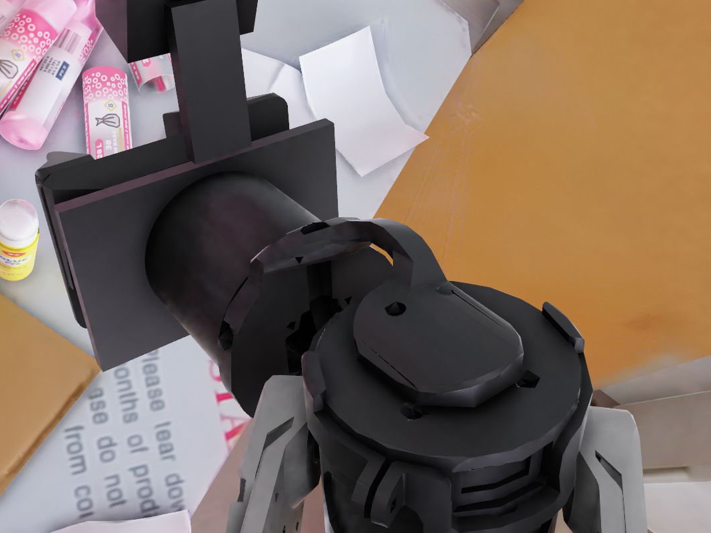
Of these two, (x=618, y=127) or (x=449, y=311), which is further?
(x=618, y=127)

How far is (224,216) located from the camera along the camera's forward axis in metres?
0.246

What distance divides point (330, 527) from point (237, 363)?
0.052 meters

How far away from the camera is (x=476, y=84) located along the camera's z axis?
76.6 centimetres

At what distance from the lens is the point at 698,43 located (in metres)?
0.665

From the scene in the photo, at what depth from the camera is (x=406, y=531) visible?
0.179 meters

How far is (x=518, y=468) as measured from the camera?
0.567ft

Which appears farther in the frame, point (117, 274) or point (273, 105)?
point (273, 105)

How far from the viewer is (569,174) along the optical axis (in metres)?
0.810

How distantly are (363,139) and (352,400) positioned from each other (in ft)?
1.584

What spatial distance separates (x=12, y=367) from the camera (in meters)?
0.490

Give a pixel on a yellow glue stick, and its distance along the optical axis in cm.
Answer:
(18, 242), 43.8 cm

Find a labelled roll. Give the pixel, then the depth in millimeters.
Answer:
(28, 124), 514 millimeters

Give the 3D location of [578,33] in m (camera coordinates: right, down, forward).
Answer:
(0.194, -0.203, 0.694)

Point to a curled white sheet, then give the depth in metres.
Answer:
[363,139], 0.638 metres

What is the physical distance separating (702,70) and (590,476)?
1.957 ft

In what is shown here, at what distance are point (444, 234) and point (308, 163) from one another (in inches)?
25.88

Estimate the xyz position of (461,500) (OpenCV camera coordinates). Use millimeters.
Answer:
(23, 50, 170)

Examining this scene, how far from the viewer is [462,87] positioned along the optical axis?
0.773m

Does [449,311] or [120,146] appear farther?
[120,146]
